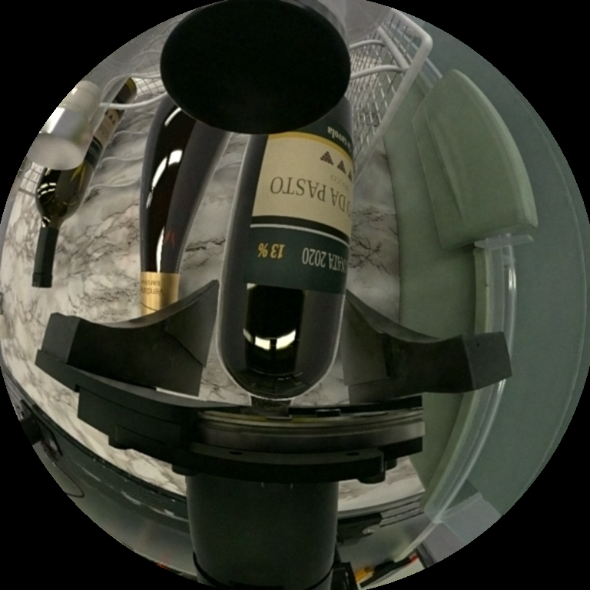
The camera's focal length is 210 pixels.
Q: what is distance of the spot at x=341, y=259 to the camera
(a) 1.9 in
(b) 8.4 in
(c) 4.0 in
A: (c) 4.0 in
Q: Tell me how far into the scene the white wire rack located at x=355, y=75 sits, measured from the camera.
(a) 1.2 in
(b) 2.2 in
A: (b) 2.2 in
Q: How far away from the viewer does the dark wine bottle located at x=297, y=208 sit?
(a) 7.5 in
(b) 3.5 in
A: (b) 3.5 in
Q: Does the gap between the lens and the spot at x=313, y=484 exceed 3 in?
(a) Yes
(b) No
A: (b) No
Q: Let me know whether the spot at x=267, y=449 is farther from the camera than 0.7 in.
(a) No
(b) Yes
A: (b) Yes
Q: Depth of the spot at x=191, y=359 from the viewer?
(a) 2.8 in
(b) 4.2 in
A: (b) 4.2 in
